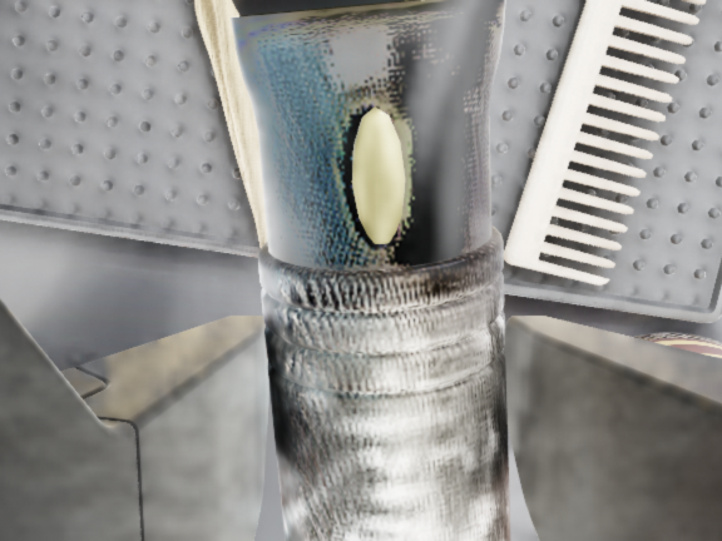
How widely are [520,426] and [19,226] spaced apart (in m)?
0.186

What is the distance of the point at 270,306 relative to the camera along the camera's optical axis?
94mm

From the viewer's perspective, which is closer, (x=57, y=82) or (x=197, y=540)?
(x=197, y=540)

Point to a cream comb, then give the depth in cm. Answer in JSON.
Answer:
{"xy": [530, 207], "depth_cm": 24.2}

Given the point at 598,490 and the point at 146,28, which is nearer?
the point at 598,490

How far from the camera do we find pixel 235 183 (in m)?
0.243

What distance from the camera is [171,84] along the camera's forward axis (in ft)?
0.777

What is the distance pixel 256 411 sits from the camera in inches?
3.59

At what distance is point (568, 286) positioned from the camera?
0.254m

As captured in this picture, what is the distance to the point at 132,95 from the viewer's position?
0.237m

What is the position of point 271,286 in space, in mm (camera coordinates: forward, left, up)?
(93, 9, -2)

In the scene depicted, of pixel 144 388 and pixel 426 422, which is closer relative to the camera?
pixel 144 388

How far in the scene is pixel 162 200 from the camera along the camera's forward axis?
0.799ft

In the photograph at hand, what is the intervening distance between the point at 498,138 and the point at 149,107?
87 mm

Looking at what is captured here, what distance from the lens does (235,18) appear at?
0.287 feet

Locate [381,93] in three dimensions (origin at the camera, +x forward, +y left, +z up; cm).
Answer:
(8.5, -0.2, 1.6)

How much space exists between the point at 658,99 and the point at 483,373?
0.165 metres

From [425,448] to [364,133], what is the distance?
3.0 cm
